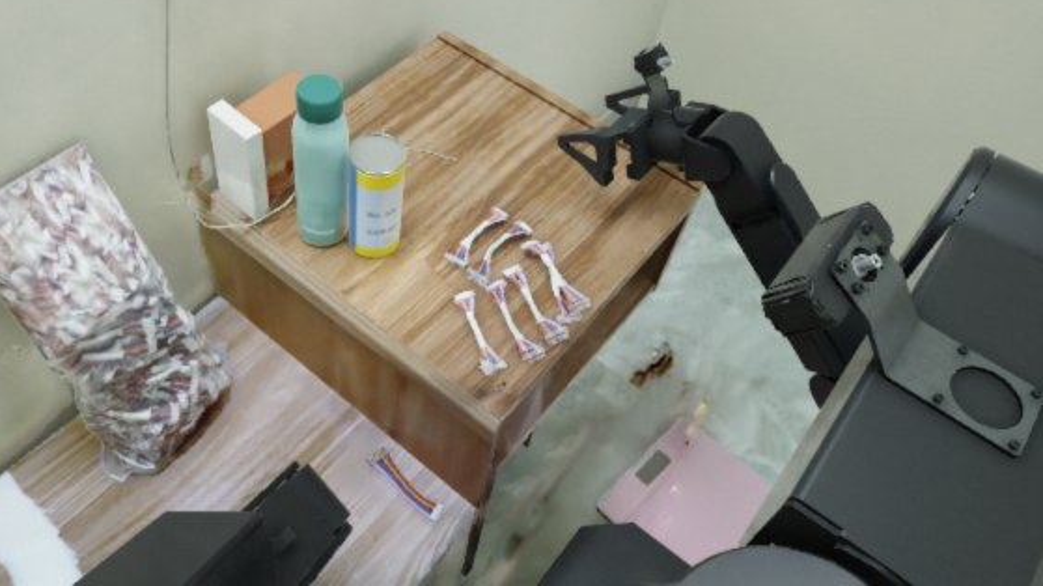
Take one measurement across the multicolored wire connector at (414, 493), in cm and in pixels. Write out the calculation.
Real size ≈ 10.7 cm
Edges: (374, 453), (438, 517)
Size in pixels = √((438 - 374)² + (517 - 453)²) = 91 px
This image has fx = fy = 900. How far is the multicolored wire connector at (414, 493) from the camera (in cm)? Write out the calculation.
Depth = focal length · real size / size in pixels = 900 · 10.7 / 91 = 105.8 cm
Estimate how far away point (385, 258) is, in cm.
100.0
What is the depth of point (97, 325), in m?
0.887
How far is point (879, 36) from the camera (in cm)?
185.1
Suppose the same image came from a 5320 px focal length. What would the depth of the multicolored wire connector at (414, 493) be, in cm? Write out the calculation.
Depth = focal length · real size / size in pixels = 5320 · 10.7 / 91 = 625.5 cm
